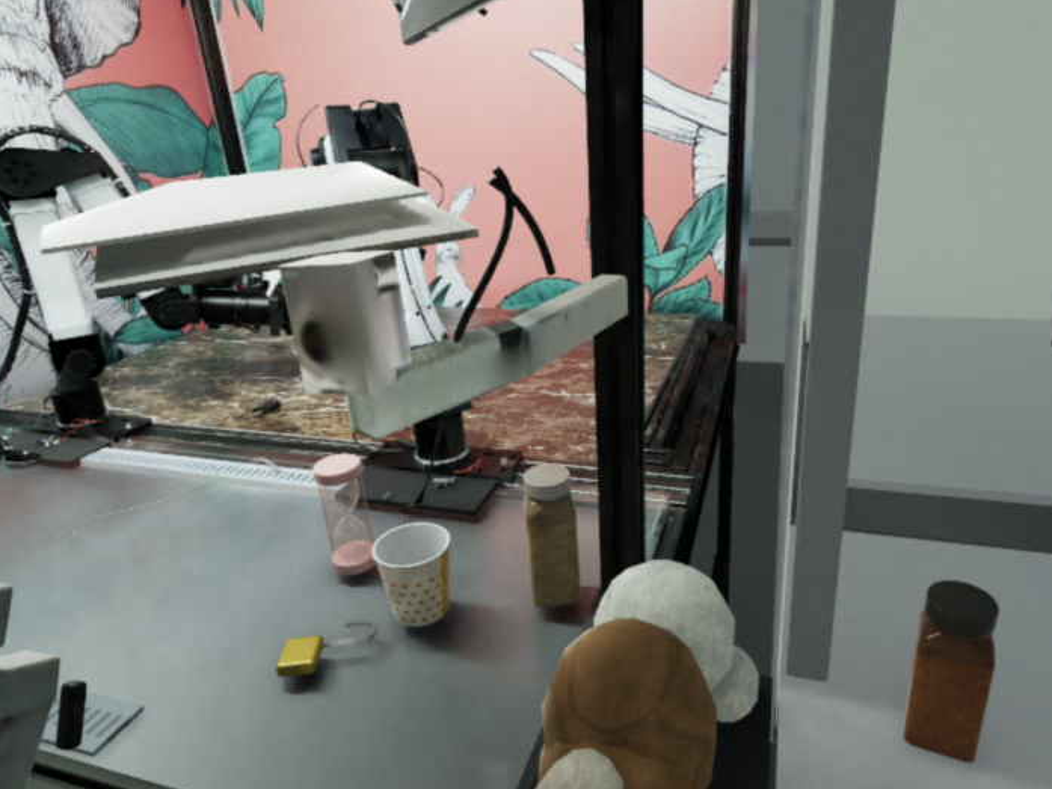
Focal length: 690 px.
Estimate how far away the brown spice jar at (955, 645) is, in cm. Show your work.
Real size ≈ 11.7 cm
Endpoints: (939, 753), (965, 582)
Apparent size = √((965 − 939)² + (753 − 582)²) = 173 px
Depth = focal length × real size ÷ apparent size = 690 × 11.7 ÷ 173 = 46.7 cm
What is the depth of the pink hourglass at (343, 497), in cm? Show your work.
Real size ≈ 11.8 cm
Endpoints: (334, 455), (359, 573)
Apparent size = √((359 − 334)² + (573 − 455)²) = 121 px
Depth = focal length × real size ÷ apparent size = 690 × 11.8 ÷ 121 = 67.3 cm
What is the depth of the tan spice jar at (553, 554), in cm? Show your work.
Real size ≈ 12.6 cm
Endpoints: (545, 464), (558, 604)
Apparent size = √((558 − 545)² + (604 − 464)²) = 141 px
Depth = focal length × real size ÷ apparent size = 690 × 12.6 ÷ 141 = 61.7 cm
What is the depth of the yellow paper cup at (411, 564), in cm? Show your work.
Real size ≈ 8.8 cm
Endpoints: (411, 523), (411, 625)
Apparent size = 625 − 523 = 102 px
Depth = focal length × real size ÷ apparent size = 690 × 8.8 ÷ 102 = 59.5 cm
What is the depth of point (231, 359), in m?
1.36
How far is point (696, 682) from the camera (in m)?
0.38
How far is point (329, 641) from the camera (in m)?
0.58
